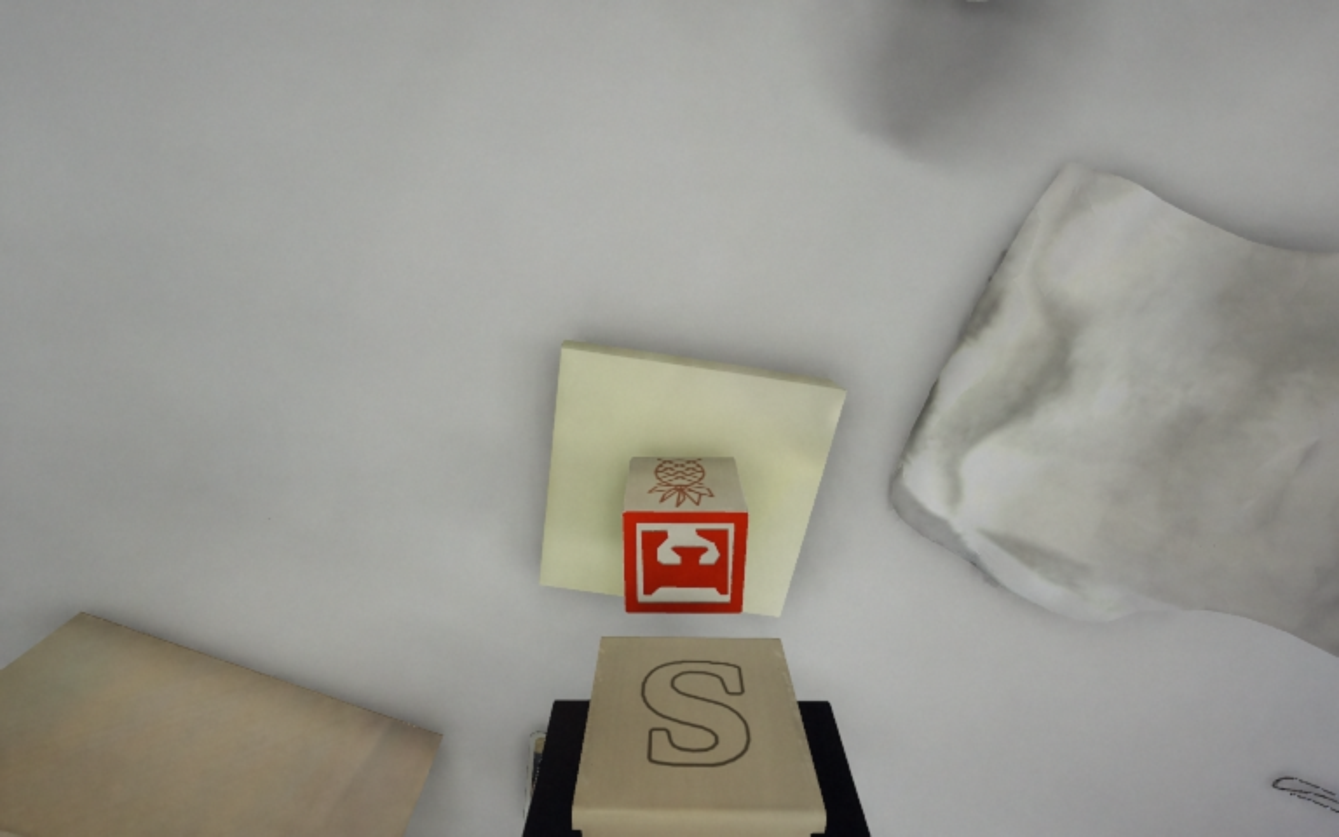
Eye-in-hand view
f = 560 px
The camera sees the letter cube seen at x=665, y=562 at a depth of 13.4 cm.
Measured across, the letter cube seen at x=665, y=562 comes to 2.9 cm.
